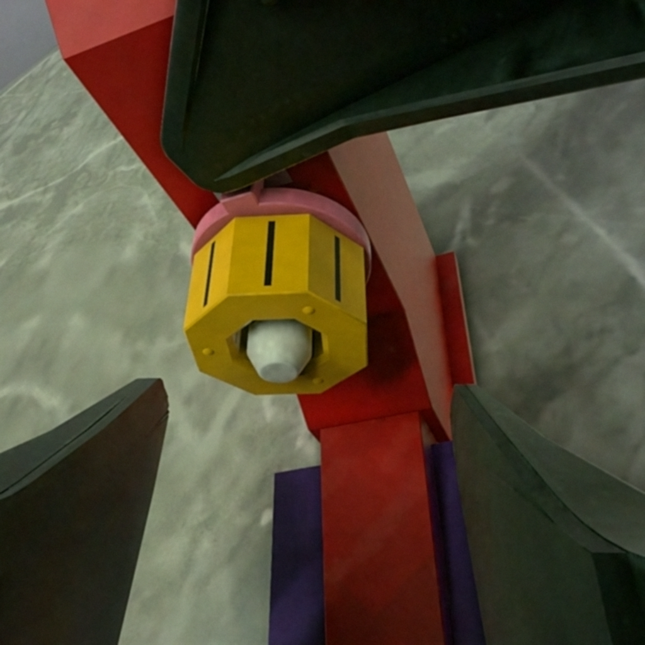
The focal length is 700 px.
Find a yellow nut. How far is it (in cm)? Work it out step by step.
Pixel: (300, 271)
Opposite edges: (186, 307), (365, 301)
Span in the image = √((365 - 186)² + (307 - 301)²) = 179 px
Real span ≈ 3.0 cm
Depth = focal length × real span / span in the image = 700 × 3.0 / 179 = 11.7 cm
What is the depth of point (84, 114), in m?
0.378
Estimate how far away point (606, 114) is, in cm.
23.7
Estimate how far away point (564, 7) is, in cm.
8.5
